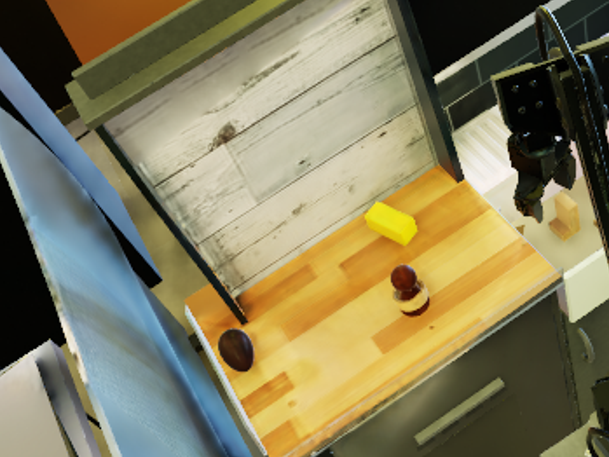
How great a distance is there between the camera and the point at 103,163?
2.20 metres

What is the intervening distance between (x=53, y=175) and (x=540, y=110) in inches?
34.62

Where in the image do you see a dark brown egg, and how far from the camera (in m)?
(229, 346), 0.988 m

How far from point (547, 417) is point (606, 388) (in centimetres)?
61.8

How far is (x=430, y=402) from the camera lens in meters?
1.01

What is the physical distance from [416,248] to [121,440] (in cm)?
43.0

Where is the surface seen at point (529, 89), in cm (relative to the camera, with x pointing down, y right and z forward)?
(-9.9, 16.0, 57.7)

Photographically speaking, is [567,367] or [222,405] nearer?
[567,367]

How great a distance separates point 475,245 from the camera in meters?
1.00

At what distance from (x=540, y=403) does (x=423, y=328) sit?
322 mm

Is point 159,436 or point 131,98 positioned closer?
point 131,98

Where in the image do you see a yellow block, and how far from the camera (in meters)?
[384, 224], 1.034 meters

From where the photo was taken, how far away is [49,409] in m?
0.84

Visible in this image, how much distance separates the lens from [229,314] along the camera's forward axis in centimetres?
106.8

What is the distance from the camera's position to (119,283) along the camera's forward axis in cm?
118.6

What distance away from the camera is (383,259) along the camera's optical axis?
3.410 feet

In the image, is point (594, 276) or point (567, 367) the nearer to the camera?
point (594, 276)

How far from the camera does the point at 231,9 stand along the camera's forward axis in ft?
2.67

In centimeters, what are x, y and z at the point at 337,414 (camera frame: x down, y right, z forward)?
(21.1, 3.8, 93.1)
